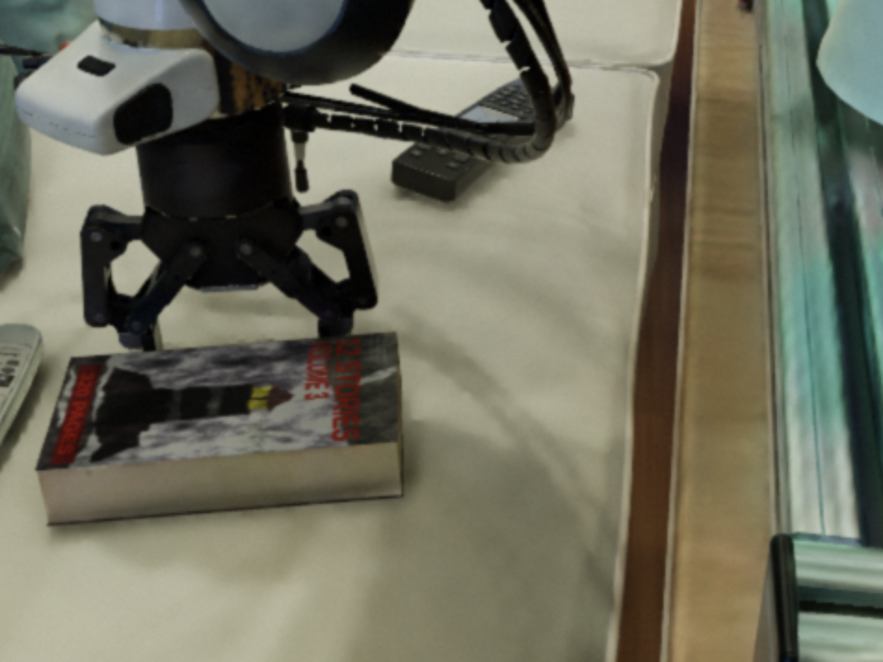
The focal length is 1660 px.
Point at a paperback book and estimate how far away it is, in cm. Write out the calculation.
Position in the image: (264, 408)
Opposite edges: (42, 443), (401, 414)
Apparent size = sqrt((401 - 42)^2 + (443 - 414)^2) = 360 px
Physical size ≈ 17.4 cm
Depth = focal length * physical size / apparent size = 1660 * 17.4 / 360 = 80.2 cm
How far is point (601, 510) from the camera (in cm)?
84.1
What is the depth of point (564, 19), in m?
1.435
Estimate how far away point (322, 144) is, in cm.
116.7
